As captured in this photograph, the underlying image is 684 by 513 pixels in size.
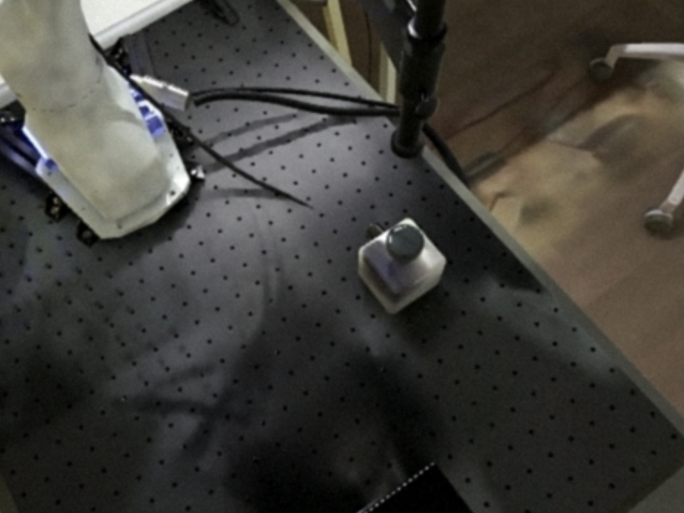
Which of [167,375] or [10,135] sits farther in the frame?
[10,135]

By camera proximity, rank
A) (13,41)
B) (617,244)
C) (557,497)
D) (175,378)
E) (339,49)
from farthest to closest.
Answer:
(617,244), (339,49), (175,378), (557,497), (13,41)

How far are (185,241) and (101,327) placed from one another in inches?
5.98

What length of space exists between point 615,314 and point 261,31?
1.113 metres

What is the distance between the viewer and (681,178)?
1633mm

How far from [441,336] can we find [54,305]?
1.587 feet

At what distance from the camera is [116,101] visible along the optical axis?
2.504 ft

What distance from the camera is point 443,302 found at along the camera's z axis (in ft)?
2.613

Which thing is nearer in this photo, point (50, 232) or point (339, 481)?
point (339, 481)

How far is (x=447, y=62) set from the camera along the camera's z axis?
1932 millimetres

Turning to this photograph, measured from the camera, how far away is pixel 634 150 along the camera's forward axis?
1808 mm

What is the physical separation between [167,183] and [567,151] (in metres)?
1.297

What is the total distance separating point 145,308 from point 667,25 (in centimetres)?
182.9

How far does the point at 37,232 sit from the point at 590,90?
5.179 feet

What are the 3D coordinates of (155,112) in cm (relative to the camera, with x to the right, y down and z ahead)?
(-25.6, -19.8, 87.7)

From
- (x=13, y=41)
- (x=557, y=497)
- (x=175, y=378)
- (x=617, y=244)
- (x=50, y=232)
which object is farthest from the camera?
(x=617, y=244)

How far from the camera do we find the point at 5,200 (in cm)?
86.1

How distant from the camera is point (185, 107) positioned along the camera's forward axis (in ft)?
2.683

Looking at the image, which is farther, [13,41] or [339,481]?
[339,481]

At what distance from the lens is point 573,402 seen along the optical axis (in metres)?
0.754

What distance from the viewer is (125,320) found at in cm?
78.9

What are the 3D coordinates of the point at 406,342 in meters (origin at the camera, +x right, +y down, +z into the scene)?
(0.074, 0.102, 0.776)

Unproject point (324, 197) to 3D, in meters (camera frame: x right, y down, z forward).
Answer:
(-0.025, -0.078, 0.858)
